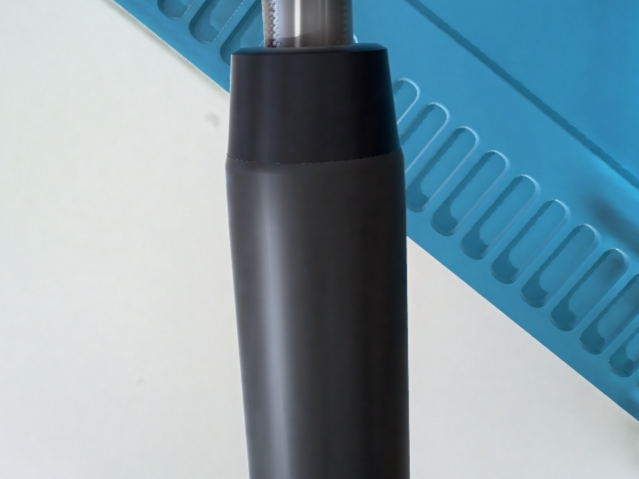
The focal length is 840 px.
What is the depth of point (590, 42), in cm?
13.9
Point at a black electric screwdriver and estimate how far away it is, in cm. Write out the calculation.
Position in the image: (299, 343)
Edge pixels: (228, 232), (406, 228)
Size in the image = sqrt((406 - 228)^2 + (232 - 228)^2) = 178 px
Physical size: about 1.7 cm
Depth = focal length * physical size / size in the image = 840 * 1.7 / 178 = 8.0 cm
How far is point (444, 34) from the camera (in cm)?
13.9
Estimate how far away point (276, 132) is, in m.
0.075
